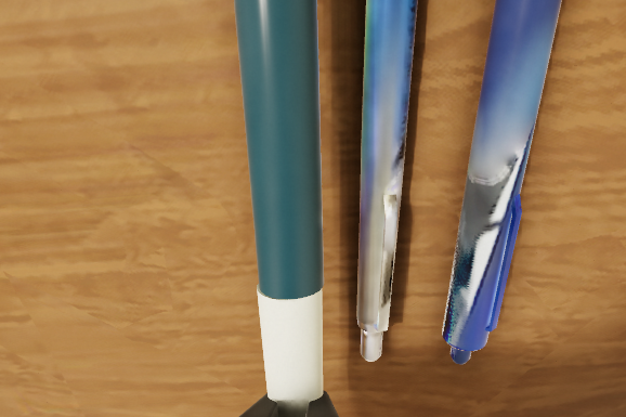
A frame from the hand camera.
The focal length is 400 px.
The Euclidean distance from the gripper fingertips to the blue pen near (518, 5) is 3.7 in.
